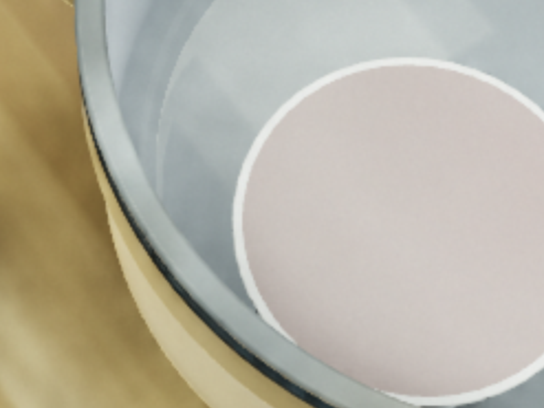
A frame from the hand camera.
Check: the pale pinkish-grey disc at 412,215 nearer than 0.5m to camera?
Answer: Yep.
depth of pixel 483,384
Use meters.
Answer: Depth: 0.226m.
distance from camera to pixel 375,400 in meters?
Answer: Its depth is about 0.210m.
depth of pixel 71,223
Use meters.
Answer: Roughly 0.280m.
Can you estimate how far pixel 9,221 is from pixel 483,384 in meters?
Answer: It's about 0.091m.
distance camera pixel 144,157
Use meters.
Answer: The depth is 0.281m.
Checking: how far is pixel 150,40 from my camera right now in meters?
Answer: 0.287m from the camera.
